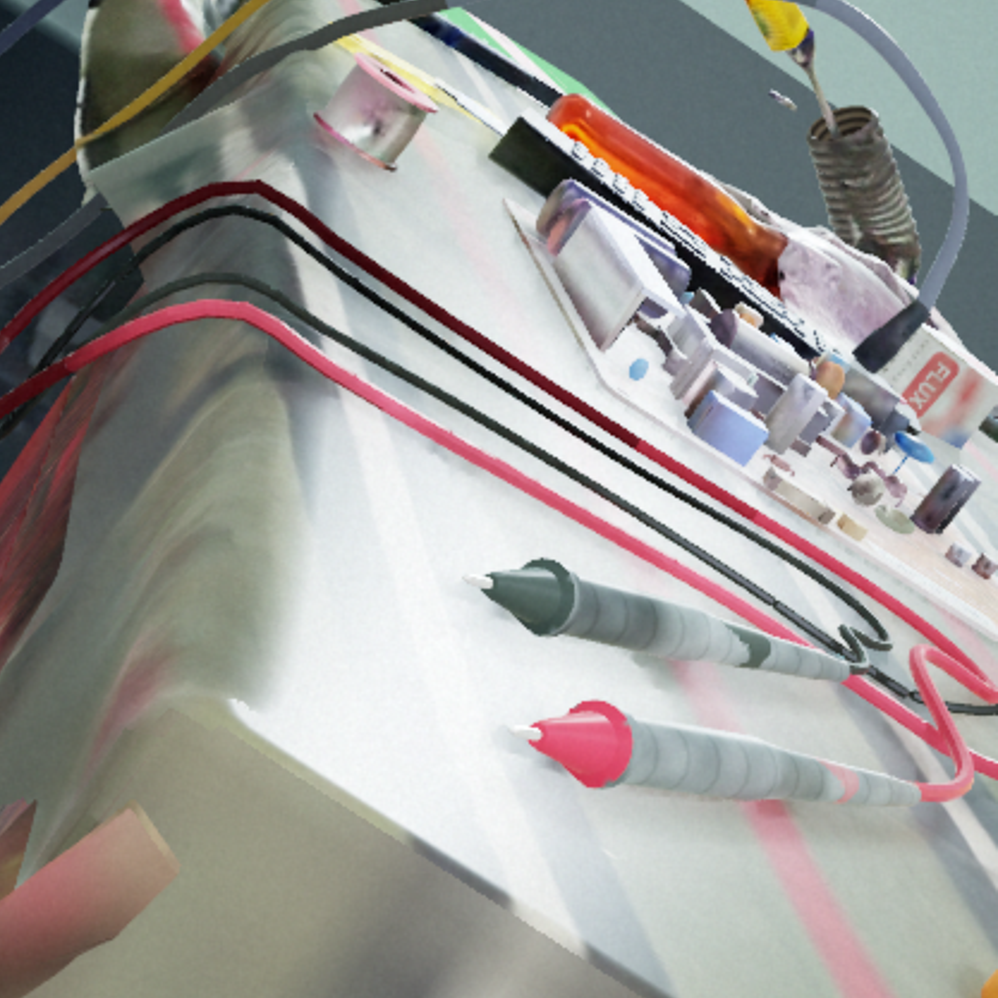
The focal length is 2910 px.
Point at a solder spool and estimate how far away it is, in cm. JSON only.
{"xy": [369, 101], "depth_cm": 82.8}
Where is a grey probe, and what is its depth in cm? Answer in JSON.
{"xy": [652, 759], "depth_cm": 44.6}
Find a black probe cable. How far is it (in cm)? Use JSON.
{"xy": [857, 656], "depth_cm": 61.6}
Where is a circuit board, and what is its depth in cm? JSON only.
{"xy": [640, 331], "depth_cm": 85.0}
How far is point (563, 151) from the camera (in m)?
0.979
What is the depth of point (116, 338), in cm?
56.4
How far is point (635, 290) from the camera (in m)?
0.776
